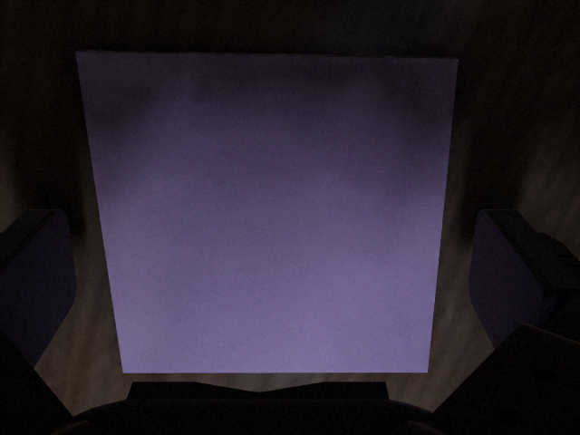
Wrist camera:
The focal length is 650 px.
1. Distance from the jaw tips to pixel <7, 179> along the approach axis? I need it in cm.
Roughly 0.7 cm ahead of the tips.
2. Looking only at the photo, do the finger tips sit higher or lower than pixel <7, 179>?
In the photo, the finger tips appear lower than pixel <7, 179>.
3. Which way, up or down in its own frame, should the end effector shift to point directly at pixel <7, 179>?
Move the gripper up.
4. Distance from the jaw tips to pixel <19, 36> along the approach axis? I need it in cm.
Roughly 0.7 cm ahead of the tips.
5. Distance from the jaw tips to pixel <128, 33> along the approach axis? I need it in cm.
Roughly 0.8 cm ahead of the tips.
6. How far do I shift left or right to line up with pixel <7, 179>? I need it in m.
Estimate: 0.060 m left.
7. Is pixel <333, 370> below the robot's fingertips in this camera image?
Yes.
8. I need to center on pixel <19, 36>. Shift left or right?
I'd say left.
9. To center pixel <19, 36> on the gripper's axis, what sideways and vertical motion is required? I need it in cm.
It's 5.2 cm left and 4.3 cm up.
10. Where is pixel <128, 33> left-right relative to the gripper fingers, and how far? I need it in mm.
Roughly 30 mm left.
